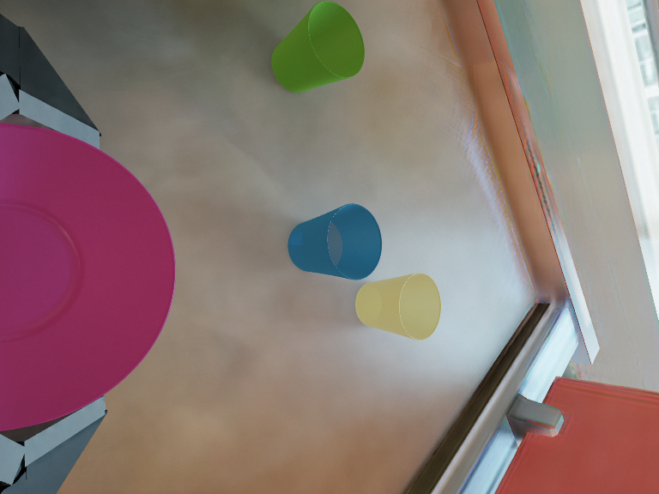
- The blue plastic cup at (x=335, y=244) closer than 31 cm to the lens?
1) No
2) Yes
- 1
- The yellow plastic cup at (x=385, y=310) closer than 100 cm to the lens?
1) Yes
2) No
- 1
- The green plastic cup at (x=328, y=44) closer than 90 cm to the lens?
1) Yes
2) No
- 1
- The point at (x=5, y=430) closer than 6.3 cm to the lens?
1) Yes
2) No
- 2
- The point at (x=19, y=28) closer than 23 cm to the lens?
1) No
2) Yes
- 2
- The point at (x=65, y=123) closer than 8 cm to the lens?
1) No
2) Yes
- 1
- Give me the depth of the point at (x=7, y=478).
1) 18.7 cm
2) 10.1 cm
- 2
